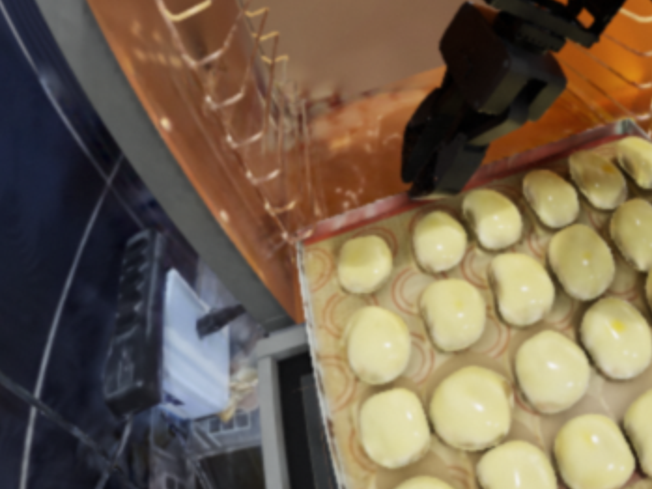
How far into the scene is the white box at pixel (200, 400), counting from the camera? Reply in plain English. Measured from the camera, the white box at pixel (200, 400) is 47.7 cm away.
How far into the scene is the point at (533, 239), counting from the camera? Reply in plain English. Measured from the camera, the point at (533, 239) is 32.8 cm away.
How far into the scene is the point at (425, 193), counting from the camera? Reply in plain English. Measured from the camera, the point at (425, 193) is 34.0 cm away.
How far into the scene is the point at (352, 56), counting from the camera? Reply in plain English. Measured from the camera, the point at (352, 56) is 62.4 cm away.
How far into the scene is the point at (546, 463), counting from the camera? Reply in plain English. Measured from the camera, the point at (546, 463) is 21.7 cm away.
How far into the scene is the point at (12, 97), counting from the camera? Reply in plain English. Measured from the camera, the point at (12, 97) is 37.9 cm away.
